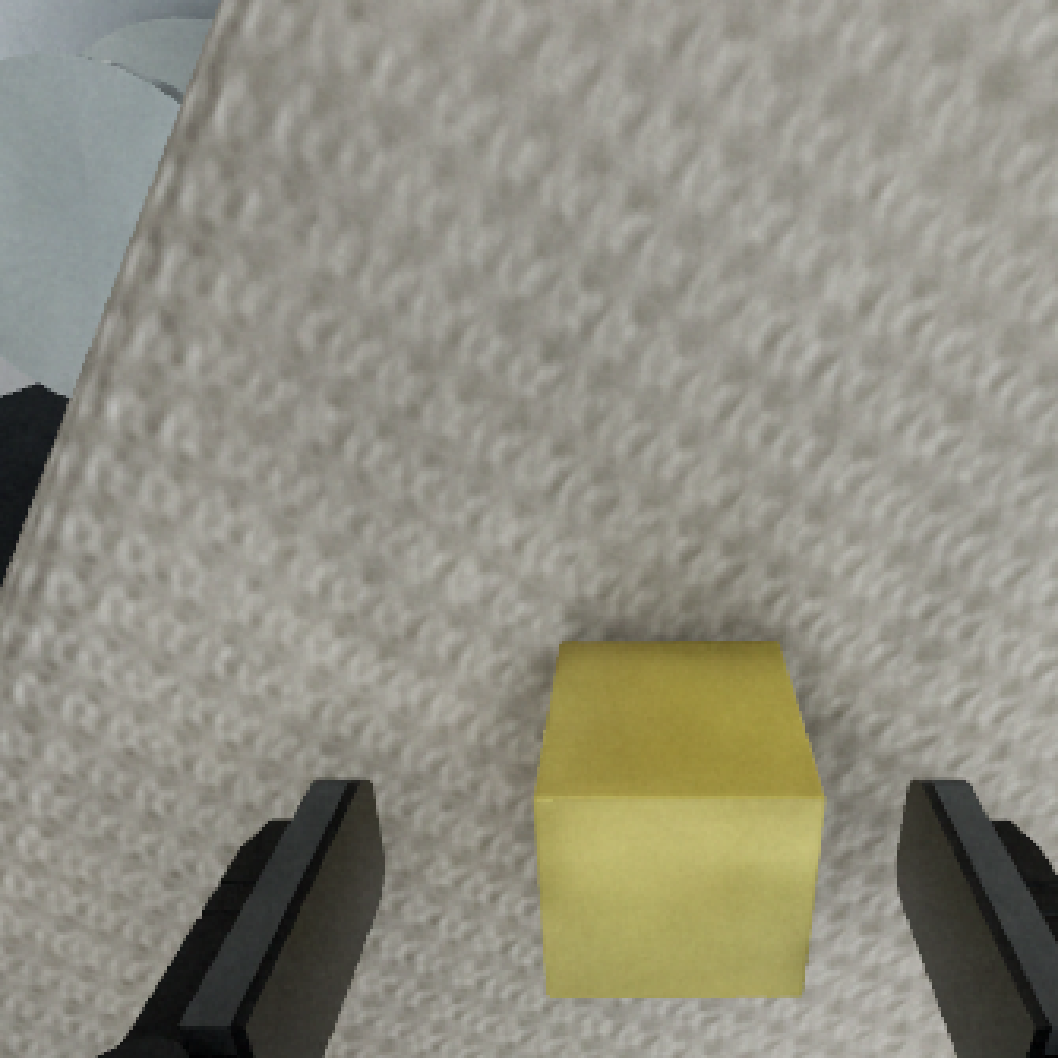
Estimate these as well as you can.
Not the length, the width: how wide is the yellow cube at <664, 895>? My estimate is 3.6 centimetres.
